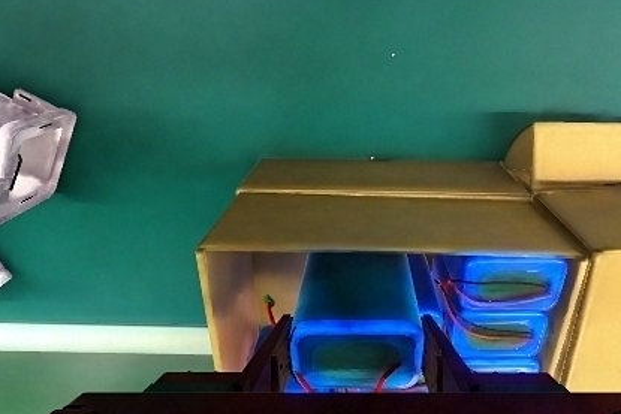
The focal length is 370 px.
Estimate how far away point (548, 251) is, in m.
0.196
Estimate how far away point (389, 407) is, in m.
0.087
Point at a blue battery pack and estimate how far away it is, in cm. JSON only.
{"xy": [376, 317], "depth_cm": 15.4}
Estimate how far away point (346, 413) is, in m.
0.085
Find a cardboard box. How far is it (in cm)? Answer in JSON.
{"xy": [391, 184], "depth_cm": 27.0}
